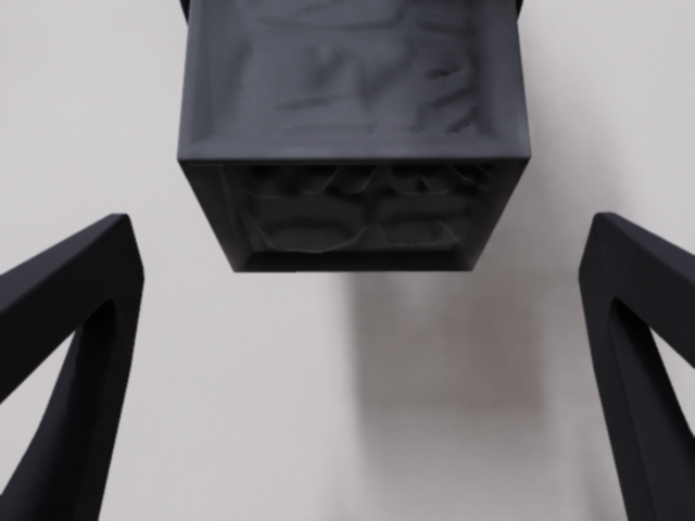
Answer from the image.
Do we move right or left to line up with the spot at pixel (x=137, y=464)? Left
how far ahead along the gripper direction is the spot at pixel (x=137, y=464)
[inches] 1.9 in
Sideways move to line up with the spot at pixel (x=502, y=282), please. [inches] Right 2.2 in
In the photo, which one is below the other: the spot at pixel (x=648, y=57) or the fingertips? The fingertips
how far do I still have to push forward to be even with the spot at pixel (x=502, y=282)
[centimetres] 10.5 cm
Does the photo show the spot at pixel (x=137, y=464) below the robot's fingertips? Yes
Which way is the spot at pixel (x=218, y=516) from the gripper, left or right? Left
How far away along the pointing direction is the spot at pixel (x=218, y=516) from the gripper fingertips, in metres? 0.032 m
